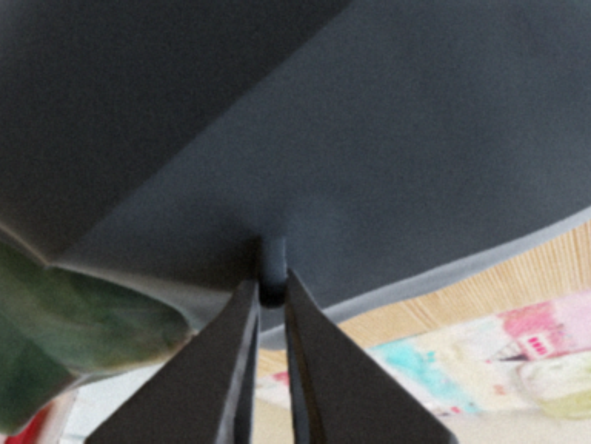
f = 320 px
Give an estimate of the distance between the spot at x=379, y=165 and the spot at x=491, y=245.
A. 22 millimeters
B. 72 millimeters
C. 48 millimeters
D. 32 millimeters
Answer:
B
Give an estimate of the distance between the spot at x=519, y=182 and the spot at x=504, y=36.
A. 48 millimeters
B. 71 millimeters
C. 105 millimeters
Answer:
A
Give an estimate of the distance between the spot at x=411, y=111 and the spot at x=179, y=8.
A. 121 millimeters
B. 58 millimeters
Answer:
B
